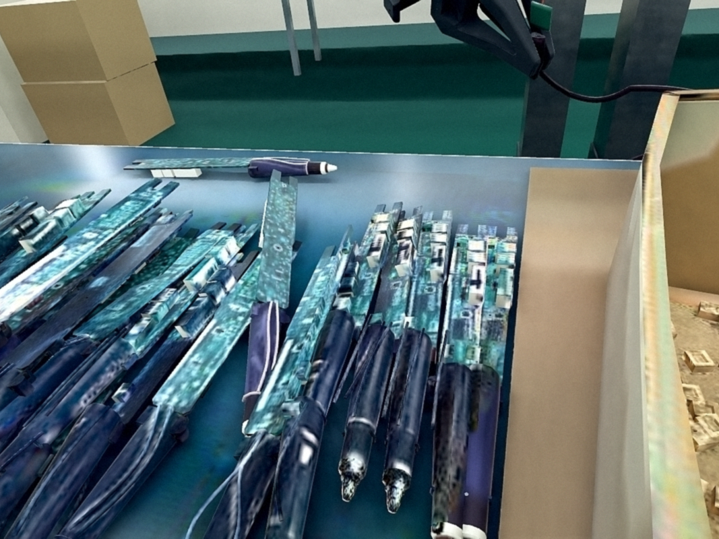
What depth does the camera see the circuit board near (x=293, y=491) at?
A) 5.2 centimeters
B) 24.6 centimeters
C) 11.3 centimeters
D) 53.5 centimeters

C) 11.3 centimeters

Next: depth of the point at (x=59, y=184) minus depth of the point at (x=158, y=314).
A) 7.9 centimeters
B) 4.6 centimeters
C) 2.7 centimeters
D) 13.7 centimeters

D) 13.7 centimeters

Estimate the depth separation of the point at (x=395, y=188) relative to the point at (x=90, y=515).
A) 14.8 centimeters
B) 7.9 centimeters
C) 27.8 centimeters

A) 14.8 centimeters

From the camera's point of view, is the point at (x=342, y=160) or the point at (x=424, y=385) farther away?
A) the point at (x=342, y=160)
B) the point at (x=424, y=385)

A) the point at (x=342, y=160)

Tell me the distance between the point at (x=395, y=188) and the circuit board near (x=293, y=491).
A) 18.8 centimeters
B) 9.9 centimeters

A) 18.8 centimeters

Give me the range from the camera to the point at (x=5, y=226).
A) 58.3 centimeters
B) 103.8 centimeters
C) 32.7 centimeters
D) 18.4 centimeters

D) 18.4 centimeters

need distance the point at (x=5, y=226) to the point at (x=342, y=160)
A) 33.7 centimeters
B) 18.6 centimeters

B) 18.6 centimeters

